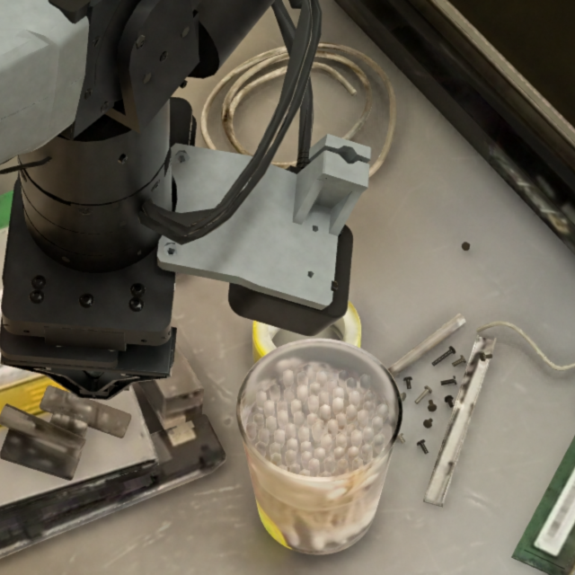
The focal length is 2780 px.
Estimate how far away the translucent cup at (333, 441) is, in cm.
116.9
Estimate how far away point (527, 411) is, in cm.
124.9
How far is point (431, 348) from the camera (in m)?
1.265
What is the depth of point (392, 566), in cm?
120.9
